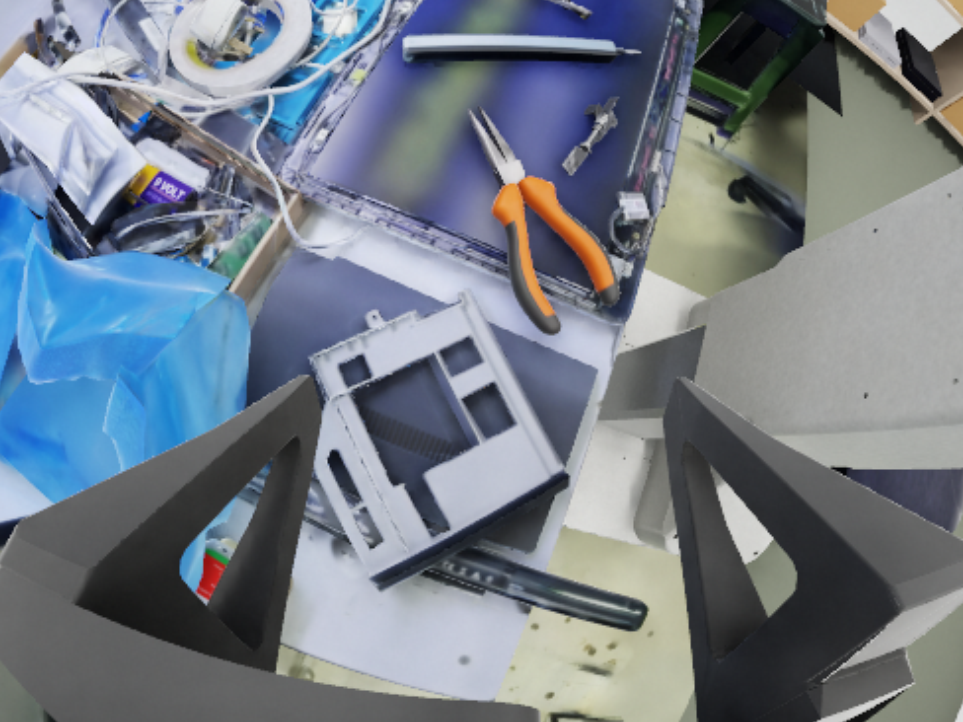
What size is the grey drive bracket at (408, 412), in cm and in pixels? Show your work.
Actual span ≈ 14.3 cm
Edges: (365, 329), (477, 542)
Span in the image = √((477 − 365)² + (542 − 329)²) = 241 px
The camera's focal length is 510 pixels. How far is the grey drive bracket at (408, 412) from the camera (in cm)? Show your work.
Distance = focal length × actual span ÷ span in the image = 510 × 14.3 ÷ 241 = 30.3 cm
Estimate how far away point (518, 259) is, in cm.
31.5
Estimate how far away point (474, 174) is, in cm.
34.0
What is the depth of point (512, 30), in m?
0.379
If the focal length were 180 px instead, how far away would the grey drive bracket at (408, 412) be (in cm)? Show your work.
Distance = focal length × actual span ÷ span in the image = 180 × 14.3 ÷ 241 = 10.7 cm
